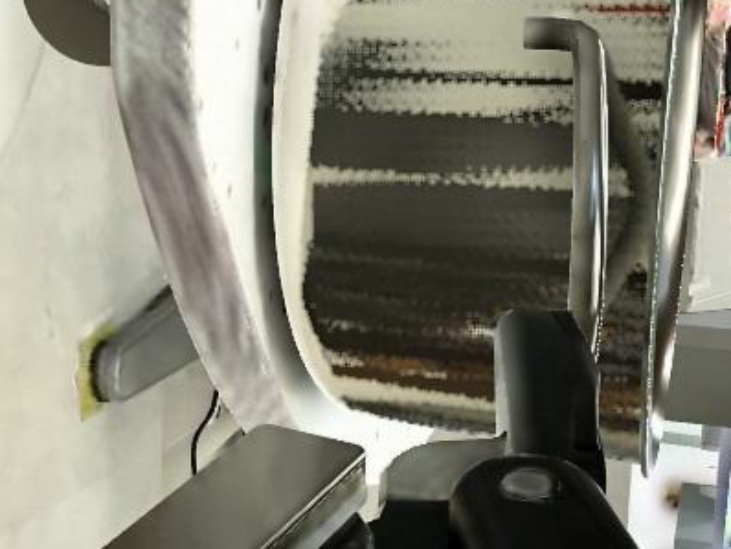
Please tell me the depth of the point at x=366, y=57 as seen from the camera. I need it in centimetres.

23.4 cm

Tell me the distance between the camera and the point at x=204, y=419. I need it in centimetres.

206.1 cm

what's the real distance the point at x=94, y=538 to the point at x=513, y=548
I need it in centimetres.

166.6 cm

Next: the point at x=105, y=538 or the point at x=445, y=158, which is closer to the camera?

the point at x=445, y=158

Seen from the camera, which is farther off, the point at x=94, y=538 or the point at x=513, y=548?

the point at x=94, y=538

Would the point at x=212, y=513 be more than 8.1 cm from the camera in this shot? True or false?

true

What's the straight distance from the point at x=212, y=513 over to the point at x=204, y=419 (centimetres)?

196.7 cm

